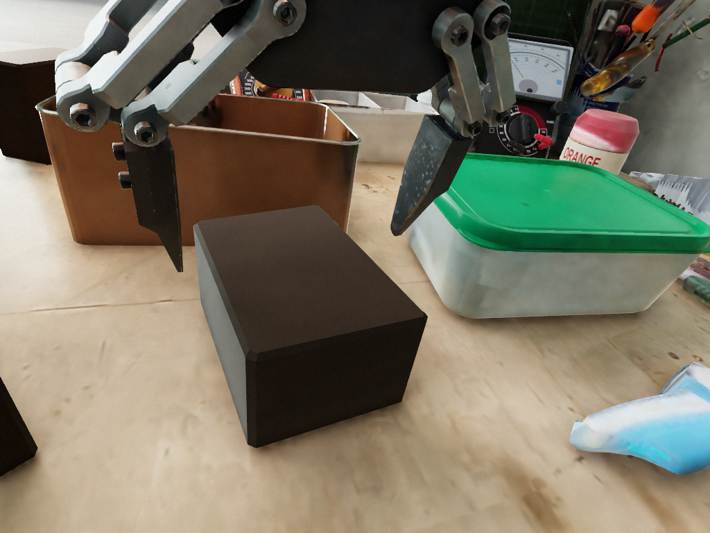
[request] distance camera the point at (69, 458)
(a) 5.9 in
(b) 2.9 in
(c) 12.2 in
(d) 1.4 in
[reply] a
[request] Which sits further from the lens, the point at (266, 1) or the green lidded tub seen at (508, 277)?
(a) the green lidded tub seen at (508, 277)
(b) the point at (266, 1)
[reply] a
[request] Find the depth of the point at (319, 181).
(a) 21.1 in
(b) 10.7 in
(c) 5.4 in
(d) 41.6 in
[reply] b
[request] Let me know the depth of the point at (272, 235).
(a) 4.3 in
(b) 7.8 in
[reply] b
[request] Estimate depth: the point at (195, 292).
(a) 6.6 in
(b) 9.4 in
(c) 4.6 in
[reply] b
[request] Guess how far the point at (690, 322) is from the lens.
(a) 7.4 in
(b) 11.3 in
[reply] b
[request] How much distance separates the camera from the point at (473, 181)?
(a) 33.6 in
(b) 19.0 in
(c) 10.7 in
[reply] c
